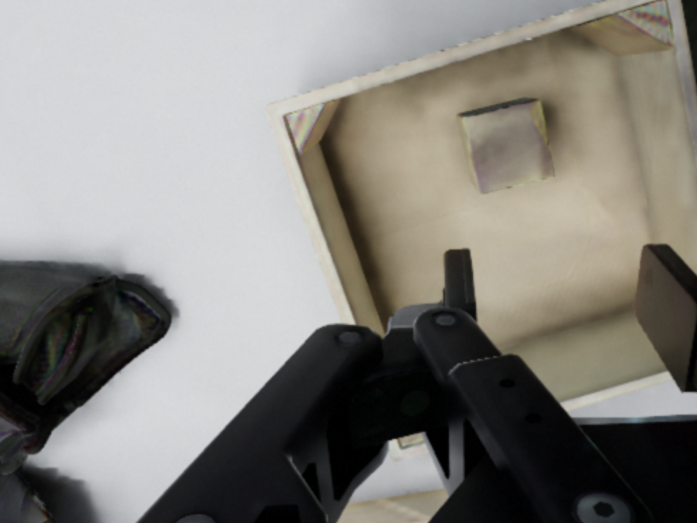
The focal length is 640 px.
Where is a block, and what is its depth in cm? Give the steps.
Location: (515, 131)
Endpoints: (464, 155), (547, 135)
Span in pixels = √((547 - 464)² + (155 - 135)²) = 85 px
Physical span ≈ 3.1 cm
Depth = focal length · physical span / span in pixels = 640 · 3.1 / 85 = 23.3 cm
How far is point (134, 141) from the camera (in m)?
0.256
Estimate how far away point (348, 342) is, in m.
0.117
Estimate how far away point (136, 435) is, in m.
0.290
